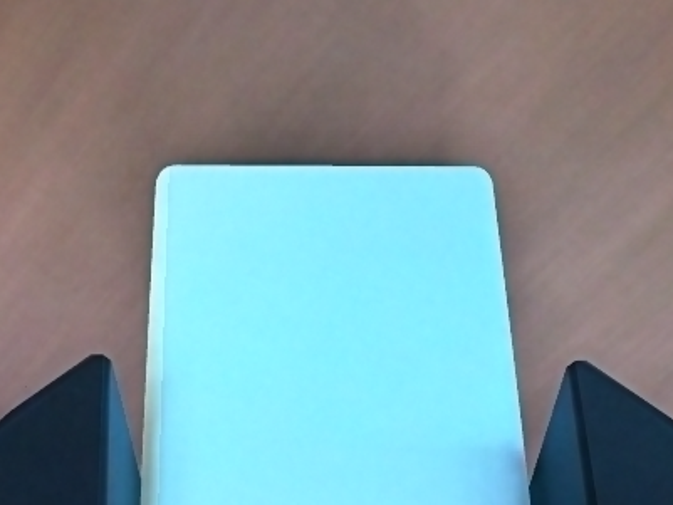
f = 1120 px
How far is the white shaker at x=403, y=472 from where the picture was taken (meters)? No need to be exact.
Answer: I'd estimate 0.09 meters.
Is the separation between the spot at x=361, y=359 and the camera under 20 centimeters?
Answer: Yes
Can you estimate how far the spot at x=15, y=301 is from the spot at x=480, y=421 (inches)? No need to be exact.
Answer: About 3 inches.
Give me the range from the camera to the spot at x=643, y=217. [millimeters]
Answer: Looks like 142 millimeters.
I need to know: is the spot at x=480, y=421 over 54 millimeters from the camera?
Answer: Yes
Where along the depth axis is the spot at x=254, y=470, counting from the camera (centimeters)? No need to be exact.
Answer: The depth is 9 centimeters.
